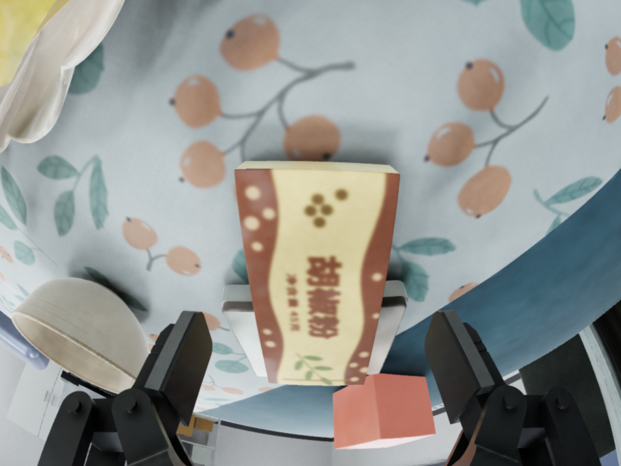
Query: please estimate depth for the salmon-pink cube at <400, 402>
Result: 22.3cm.
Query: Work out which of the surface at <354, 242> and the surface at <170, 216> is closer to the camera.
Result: The surface at <354, 242>.
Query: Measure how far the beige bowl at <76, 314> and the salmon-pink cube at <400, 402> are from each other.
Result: 27.0cm.
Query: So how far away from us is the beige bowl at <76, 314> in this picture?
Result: 11.6cm.
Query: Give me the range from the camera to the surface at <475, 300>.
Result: 16.8cm.
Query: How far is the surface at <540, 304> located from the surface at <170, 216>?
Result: 28.1cm.
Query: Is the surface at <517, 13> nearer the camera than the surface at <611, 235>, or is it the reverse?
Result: The surface at <517, 13>.
